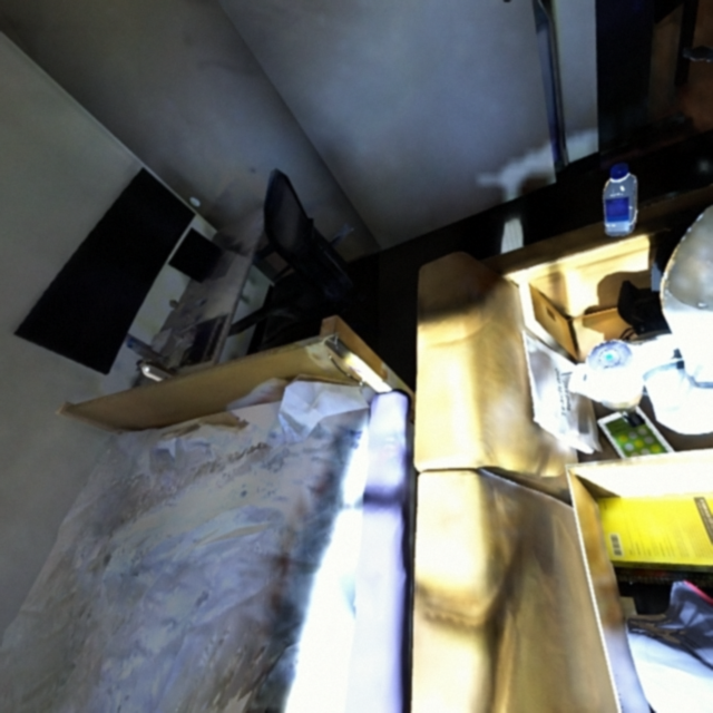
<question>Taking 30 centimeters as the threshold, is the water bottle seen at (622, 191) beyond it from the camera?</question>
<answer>Yes.</answer>
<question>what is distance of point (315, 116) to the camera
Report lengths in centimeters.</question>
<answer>183</answer>
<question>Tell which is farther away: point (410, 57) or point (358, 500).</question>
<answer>point (410, 57)</answer>
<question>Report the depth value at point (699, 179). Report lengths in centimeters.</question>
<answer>154</answer>
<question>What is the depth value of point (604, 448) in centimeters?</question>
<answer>87</answer>
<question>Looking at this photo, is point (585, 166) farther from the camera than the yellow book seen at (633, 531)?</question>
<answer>Yes.</answer>
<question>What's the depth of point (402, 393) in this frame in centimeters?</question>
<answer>94</answer>
